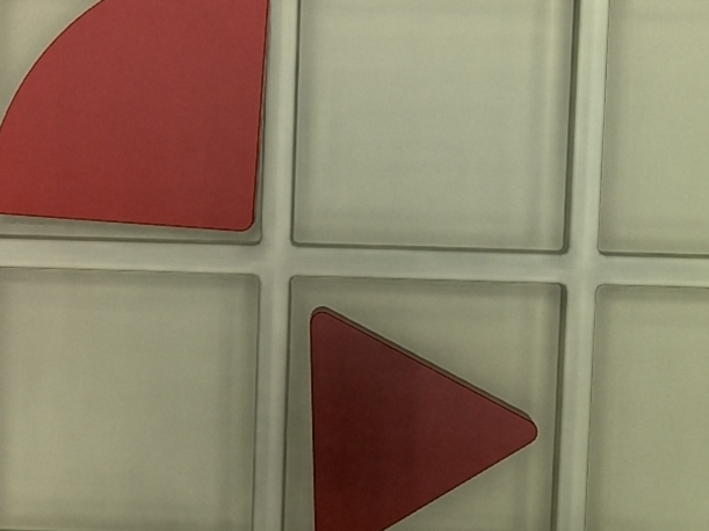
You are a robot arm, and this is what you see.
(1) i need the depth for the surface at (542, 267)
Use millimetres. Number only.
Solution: 144
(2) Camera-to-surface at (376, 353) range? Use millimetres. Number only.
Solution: 142
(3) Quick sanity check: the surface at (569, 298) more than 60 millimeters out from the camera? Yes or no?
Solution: yes
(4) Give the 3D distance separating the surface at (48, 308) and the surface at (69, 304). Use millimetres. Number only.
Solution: 2
